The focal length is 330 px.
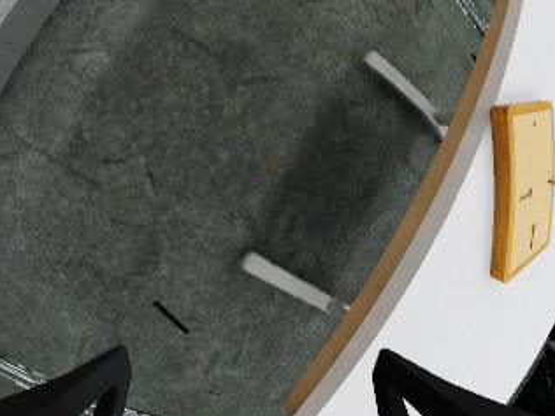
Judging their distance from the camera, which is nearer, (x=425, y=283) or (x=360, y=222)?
(x=425, y=283)

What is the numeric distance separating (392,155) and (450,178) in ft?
3.03

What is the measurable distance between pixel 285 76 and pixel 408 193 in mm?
636

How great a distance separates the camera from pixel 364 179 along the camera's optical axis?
109.6 cm

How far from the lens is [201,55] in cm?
81.7

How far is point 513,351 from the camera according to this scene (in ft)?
1.25

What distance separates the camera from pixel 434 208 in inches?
10.08

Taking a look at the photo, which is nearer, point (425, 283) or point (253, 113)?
point (425, 283)

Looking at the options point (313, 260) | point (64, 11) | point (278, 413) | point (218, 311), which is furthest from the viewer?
point (278, 413)

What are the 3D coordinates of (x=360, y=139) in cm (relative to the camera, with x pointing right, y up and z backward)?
(27.9, 23.0, -106.0)

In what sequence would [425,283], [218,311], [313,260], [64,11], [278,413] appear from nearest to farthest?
[425,283]
[64,11]
[218,311]
[313,260]
[278,413]

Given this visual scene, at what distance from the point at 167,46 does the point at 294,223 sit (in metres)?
0.64

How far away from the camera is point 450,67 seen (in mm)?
1175

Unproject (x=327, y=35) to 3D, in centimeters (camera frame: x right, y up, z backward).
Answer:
(16.6, 54.9, -94.5)

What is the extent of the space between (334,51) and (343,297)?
85.3cm

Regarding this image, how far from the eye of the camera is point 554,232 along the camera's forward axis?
355mm

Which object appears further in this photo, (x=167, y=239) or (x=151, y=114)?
(x=167, y=239)

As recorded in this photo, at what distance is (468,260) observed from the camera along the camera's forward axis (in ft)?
0.87

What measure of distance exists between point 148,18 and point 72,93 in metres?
0.28

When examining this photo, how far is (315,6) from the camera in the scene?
0.91 m

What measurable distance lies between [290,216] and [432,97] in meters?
0.76

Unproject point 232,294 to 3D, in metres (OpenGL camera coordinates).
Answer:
(-0.138, -0.267, -0.988)

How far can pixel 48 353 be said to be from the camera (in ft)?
2.56
